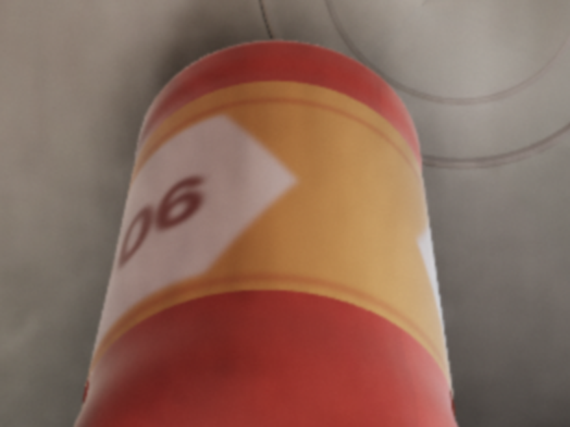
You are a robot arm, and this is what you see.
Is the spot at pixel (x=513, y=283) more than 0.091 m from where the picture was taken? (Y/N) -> Y.
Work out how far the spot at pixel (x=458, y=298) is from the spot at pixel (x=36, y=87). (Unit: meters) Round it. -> 0.06 m
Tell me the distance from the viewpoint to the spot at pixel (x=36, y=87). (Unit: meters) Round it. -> Looks like 0.14 m.
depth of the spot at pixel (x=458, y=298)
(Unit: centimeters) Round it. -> The depth is 14 cm.
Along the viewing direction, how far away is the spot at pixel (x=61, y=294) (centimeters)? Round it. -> Its depth is about 14 cm.
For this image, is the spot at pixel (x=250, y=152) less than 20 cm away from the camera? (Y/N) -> Y.
